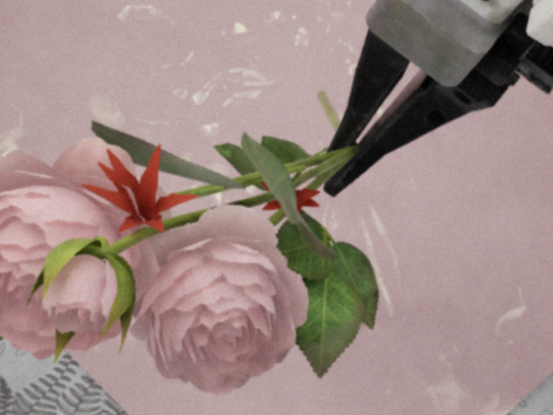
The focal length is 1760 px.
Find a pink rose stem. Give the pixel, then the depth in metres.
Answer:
[236, 289], 0.516 metres

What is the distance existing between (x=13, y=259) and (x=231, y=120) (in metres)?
0.597

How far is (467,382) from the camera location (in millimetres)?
994

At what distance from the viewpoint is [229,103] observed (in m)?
1.095

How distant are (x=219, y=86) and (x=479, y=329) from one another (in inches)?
9.04

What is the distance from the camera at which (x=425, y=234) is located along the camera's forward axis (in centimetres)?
104.4

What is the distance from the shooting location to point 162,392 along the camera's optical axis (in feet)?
3.266

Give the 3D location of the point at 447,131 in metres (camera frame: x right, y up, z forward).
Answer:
(0.105, 0.047, 1.081)

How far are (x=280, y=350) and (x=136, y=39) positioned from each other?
0.613 m

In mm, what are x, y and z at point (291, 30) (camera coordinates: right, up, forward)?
(10, 113, 1123)

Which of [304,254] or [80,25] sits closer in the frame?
[304,254]

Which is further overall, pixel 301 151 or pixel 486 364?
pixel 486 364

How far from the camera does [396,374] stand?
39.29 inches

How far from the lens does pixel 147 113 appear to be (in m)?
1.092

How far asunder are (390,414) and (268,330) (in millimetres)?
473

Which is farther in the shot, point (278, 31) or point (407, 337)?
point (278, 31)

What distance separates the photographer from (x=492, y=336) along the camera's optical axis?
1.009 metres

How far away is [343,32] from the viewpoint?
3.679 feet
